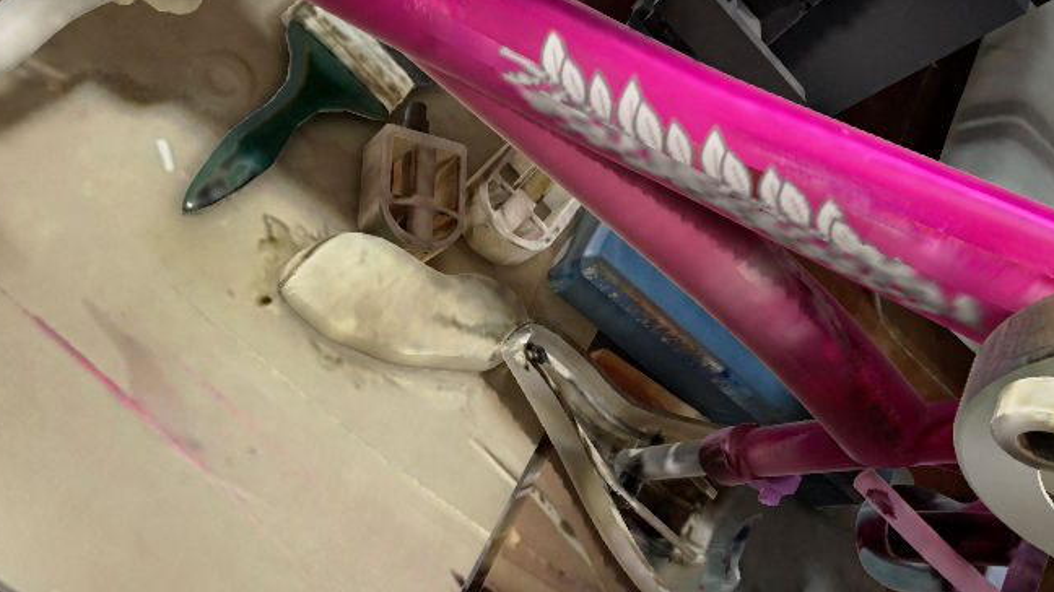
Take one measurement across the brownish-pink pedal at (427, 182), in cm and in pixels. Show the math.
Actual size: about 6.6 cm
Opposite edges: (361, 177), (464, 185)
Size in pixels = sqrt((464 - 361)^2 + (185 - 177)^2) = 103 px
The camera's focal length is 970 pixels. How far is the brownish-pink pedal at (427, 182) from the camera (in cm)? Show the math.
Distance from the camera = focal length * actual size / size in pixels = 970 * 6.6 / 103 = 62.2 cm
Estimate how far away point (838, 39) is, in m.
0.932
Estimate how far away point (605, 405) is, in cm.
61.9
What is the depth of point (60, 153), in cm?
53.2
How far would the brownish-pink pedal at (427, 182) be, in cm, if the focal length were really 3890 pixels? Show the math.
Distance from the camera = focal length * actual size / size in pixels = 3890 * 6.6 / 103 = 249.3 cm
